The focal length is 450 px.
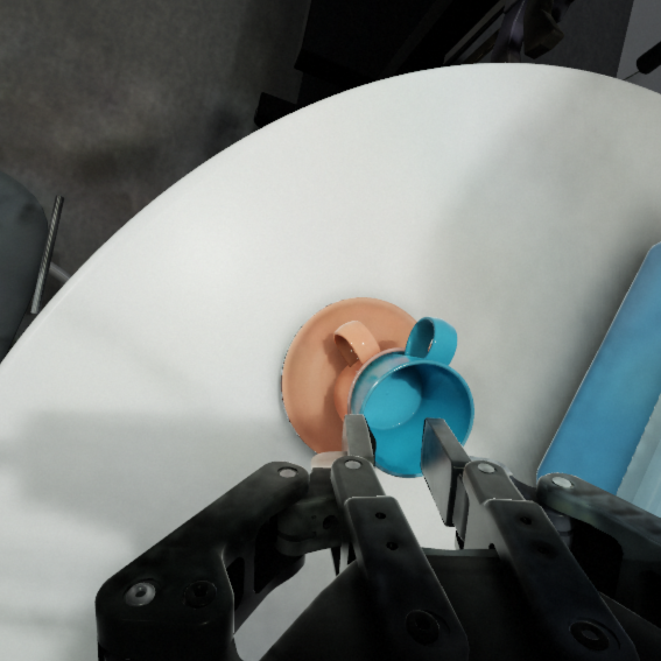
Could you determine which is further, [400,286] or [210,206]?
[400,286]

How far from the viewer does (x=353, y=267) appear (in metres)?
0.278

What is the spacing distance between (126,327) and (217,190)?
0.297ft

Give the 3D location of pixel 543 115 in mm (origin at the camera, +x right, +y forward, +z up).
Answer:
(153, 324, 154)

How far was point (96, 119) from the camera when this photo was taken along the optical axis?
1.199 metres

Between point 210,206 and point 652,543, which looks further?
point 210,206

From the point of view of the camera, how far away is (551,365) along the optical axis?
325 millimetres

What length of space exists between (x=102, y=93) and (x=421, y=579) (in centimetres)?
146.0

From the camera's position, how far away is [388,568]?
78 mm

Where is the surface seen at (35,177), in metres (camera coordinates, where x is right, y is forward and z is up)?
(-0.763, 1.152, 0.396)

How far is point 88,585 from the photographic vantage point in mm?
229

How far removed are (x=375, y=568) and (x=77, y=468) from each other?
0.207 m

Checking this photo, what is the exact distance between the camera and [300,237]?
0.876ft

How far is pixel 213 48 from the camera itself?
4.256 ft

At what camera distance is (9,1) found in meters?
1.140

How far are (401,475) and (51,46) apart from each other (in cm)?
146.7

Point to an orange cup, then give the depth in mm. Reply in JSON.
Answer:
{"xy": [357, 338], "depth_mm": 228}

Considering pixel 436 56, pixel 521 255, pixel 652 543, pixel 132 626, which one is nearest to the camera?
pixel 132 626
